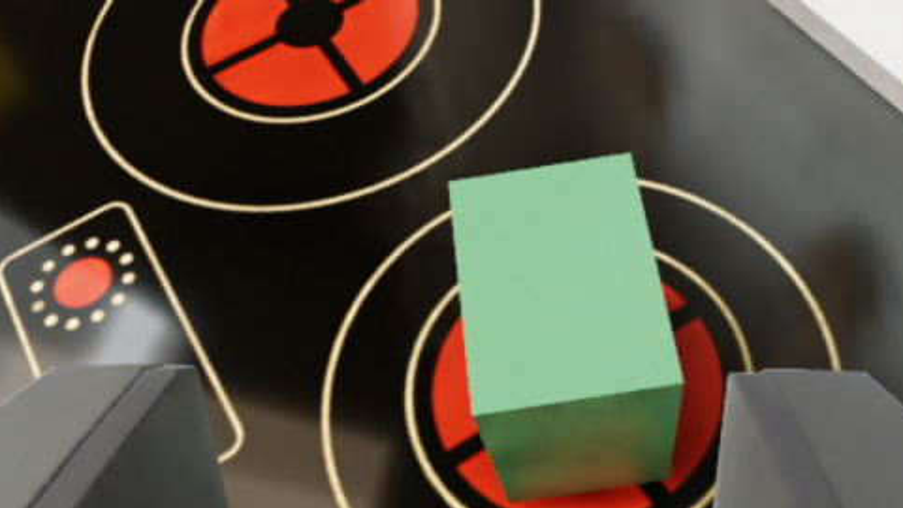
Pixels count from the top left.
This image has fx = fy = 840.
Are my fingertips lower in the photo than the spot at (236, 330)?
yes
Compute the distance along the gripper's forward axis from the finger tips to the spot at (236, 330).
approx. 70 millimeters
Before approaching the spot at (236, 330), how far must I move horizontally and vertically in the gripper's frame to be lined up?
left by 50 millimeters, down by 25 millimeters
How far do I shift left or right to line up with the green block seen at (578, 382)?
right by 12 millimeters
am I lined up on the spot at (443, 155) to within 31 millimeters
yes
